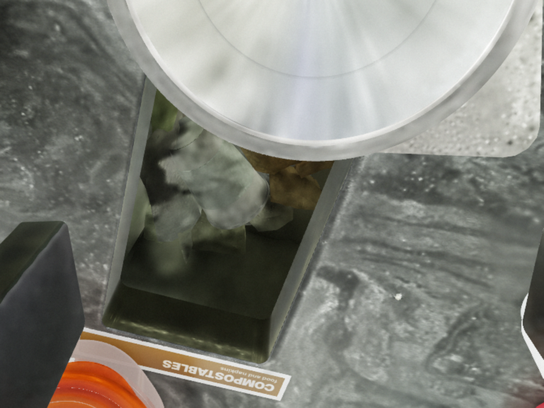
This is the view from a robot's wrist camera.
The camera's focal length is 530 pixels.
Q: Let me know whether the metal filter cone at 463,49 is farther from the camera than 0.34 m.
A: no
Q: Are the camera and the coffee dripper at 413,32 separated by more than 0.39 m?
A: no
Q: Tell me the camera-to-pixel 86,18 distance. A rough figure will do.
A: 0.30 m
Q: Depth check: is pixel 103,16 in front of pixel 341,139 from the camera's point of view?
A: no
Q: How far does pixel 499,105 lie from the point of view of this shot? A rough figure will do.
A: 0.15 m
